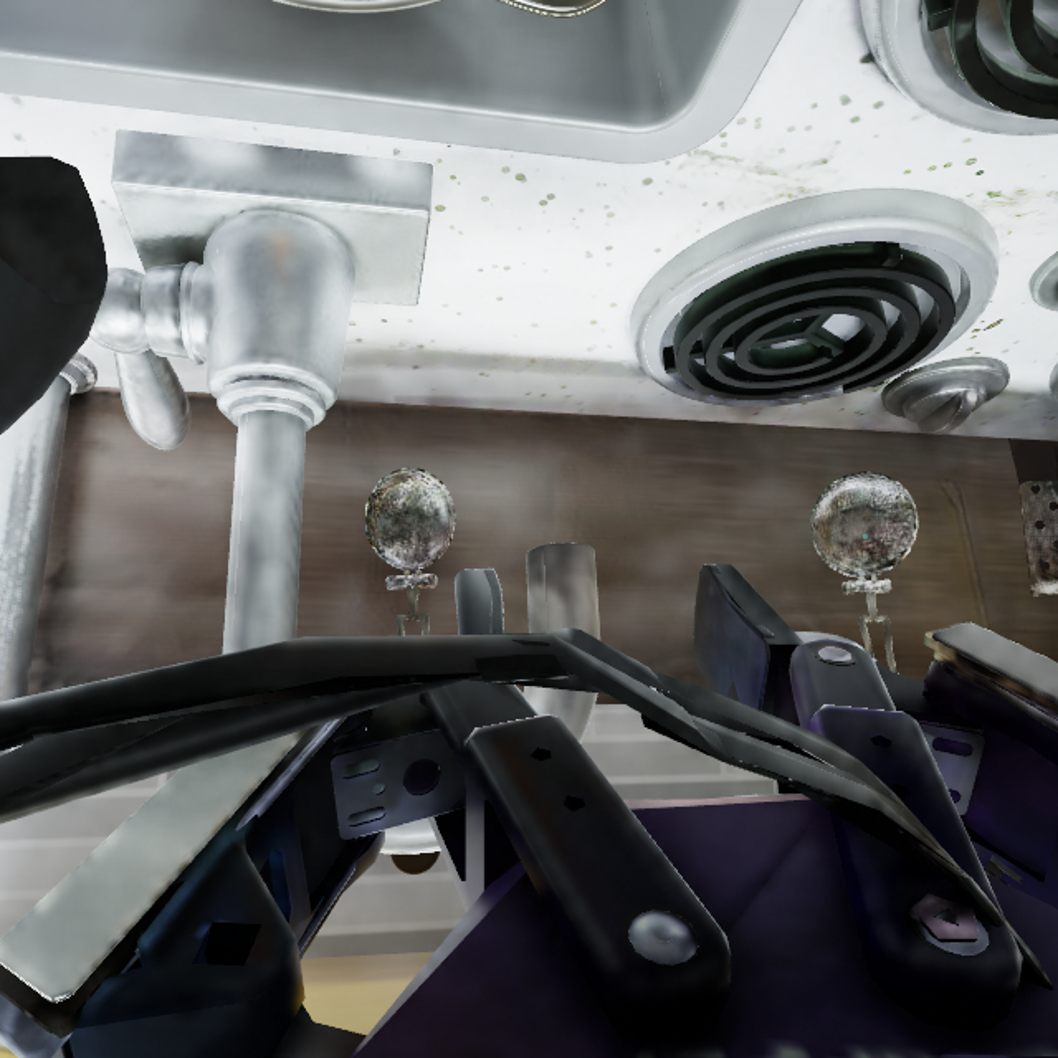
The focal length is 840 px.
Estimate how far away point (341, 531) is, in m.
0.378
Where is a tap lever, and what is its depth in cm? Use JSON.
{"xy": [134, 303], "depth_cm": 24.2}
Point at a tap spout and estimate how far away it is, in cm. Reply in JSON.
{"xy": [263, 526], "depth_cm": 22.8}
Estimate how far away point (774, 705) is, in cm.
13.7
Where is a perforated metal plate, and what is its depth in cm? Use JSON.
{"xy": [1038, 508], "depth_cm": 37.3}
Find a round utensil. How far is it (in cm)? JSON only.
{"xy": [407, 523], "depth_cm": 33.4}
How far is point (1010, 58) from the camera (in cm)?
21.6
